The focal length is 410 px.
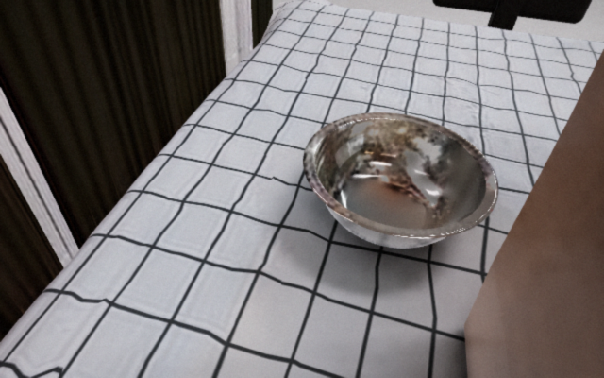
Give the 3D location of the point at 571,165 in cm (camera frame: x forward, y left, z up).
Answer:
(14.5, -9.5, 0.8)

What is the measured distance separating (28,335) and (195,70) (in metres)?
0.74

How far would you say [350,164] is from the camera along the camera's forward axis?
0.34m

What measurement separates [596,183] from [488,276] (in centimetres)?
10.3

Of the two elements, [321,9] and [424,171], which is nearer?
[424,171]

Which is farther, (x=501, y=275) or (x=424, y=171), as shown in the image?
(x=424, y=171)

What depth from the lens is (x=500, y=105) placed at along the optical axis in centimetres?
45.2

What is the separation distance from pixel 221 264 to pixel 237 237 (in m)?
0.03

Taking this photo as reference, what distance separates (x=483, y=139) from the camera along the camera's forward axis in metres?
0.40

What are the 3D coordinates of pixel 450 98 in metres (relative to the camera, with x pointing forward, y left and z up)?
(0.454, -0.163, 0.099)

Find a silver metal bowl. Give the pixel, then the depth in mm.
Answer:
[436,171], 334 mm

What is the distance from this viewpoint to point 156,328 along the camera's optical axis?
0.802 ft

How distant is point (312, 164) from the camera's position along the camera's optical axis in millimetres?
289

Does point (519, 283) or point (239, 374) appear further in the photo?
point (239, 374)

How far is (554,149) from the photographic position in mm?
162

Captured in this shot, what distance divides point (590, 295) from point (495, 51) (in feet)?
1.68

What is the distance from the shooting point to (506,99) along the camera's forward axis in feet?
1.51

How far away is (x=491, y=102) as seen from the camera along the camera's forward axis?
0.46 meters
